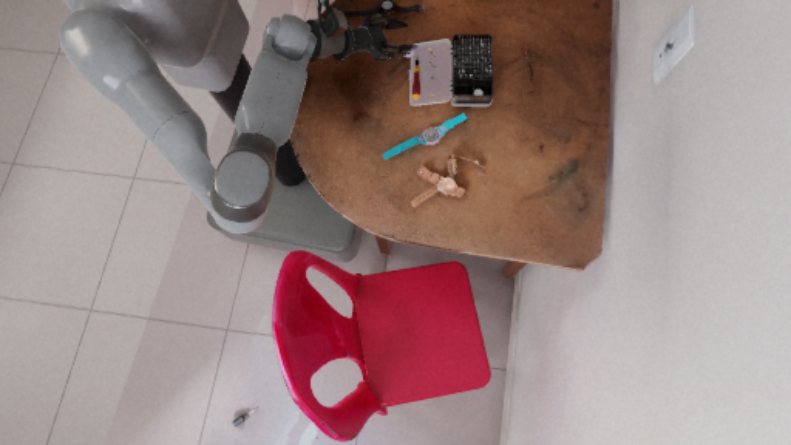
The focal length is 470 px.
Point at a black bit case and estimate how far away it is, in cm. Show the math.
Position in the image: (467, 59)
Opposite edges: (409, 70), (492, 70)
Span in pixels = 492 - 409 = 83 px
Actual span ≈ 19.7 cm
Depth = focal length × actual span / span in pixels = 470 × 19.7 / 83 = 111.6 cm
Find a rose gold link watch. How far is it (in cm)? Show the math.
Position in the image: (444, 183)
Opposite edges: (418, 171), (463, 194)
Span in pixels = √((463 - 418)² + (194 - 171)²) = 51 px
Actual span ≈ 11.1 cm
Depth = focal length × actual span / span in pixels = 470 × 11.1 / 51 = 102.3 cm
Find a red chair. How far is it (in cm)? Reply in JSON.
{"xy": [414, 326], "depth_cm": 148.9}
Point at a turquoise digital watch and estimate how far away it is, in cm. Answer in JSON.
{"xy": [407, 144], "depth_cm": 106.1}
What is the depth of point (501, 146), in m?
1.069
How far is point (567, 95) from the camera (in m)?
1.097
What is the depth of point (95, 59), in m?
0.733
